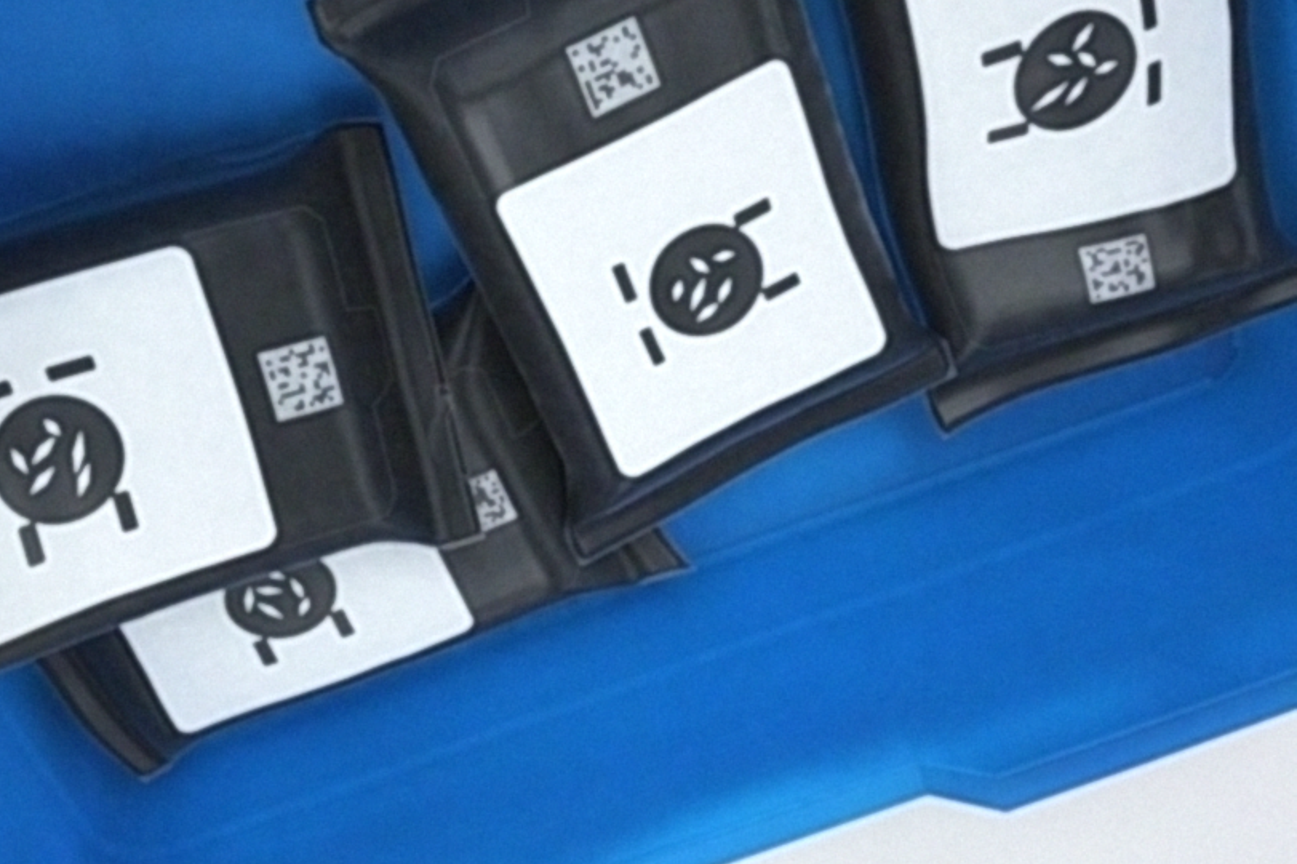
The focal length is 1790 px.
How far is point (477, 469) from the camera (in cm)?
35.2
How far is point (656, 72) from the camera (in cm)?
29.9
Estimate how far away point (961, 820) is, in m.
0.47
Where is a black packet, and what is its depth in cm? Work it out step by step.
Location: (558, 80)
Opposite edges: (463, 261), (826, 81)
Apparent size = √((826 − 463)² + (261 − 81)²) = 405 px
Real size ≈ 7.0 cm
Distance from the camera = focal length × real size ÷ apparent size = 1790 × 7.0 ÷ 405 = 30.9 cm
